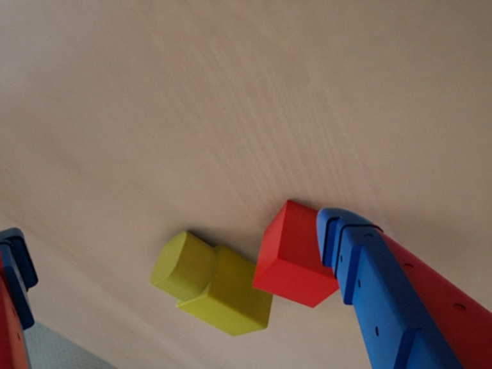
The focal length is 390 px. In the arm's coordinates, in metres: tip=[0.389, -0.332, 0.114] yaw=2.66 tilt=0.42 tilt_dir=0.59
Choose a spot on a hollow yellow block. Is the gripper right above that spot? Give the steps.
Hollow yellow block: at (215, 281)
Spot straight below the gripper: (292, 76)
Error right in the image ≈ -0.027 m
Error up in the image ≈ -0.109 m
Image right, in the arm's axes = (cos(yaw), sin(yaw)) = (cos(2.66), sin(2.66)) = (-0.886, 0.463)
Image up, in the arm's axes = (-sin(yaw), cos(yaw)) = (-0.463, -0.886)
Move = error right * image right + error up * image up = -0.027 * (-0.886, 0.463) + (-0.109) * (-0.463, -0.886) = (0.074, 0.084) m
New position = tip + move = (0.389, -0.332) + (0.074, 0.084) = (0.463, -0.248) m
Length of the move = sqrt(0.074^2 + 0.084^2) = 0.112 m
Lined up (within 0.02 m)? 0.112 >= 0.02, so no
